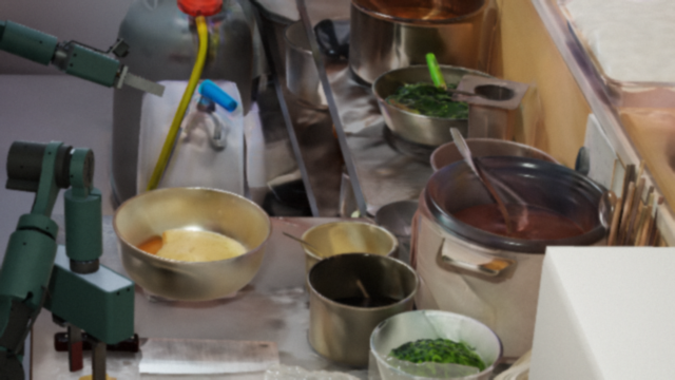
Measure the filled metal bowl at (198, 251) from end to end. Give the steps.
Actual size ≈ 20.4 cm
Opposite edges: (117, 243), (266, 243)
Size in pixels = 266 − 117 = 149 px
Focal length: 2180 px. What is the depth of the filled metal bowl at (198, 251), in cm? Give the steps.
Distance from the camera = focal length × actual size ÷ size in pixels = 2180 × 20.4 ÷ 149 = 298.5 cm
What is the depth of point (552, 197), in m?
3.048
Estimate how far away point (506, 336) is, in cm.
290.2
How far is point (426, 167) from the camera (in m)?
3.509
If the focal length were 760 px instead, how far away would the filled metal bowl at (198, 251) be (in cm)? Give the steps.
Distance from the camera = focal length × actual size ÷ size in pixels = 760 × 20.4 ÷ 149 = 104.1 cm
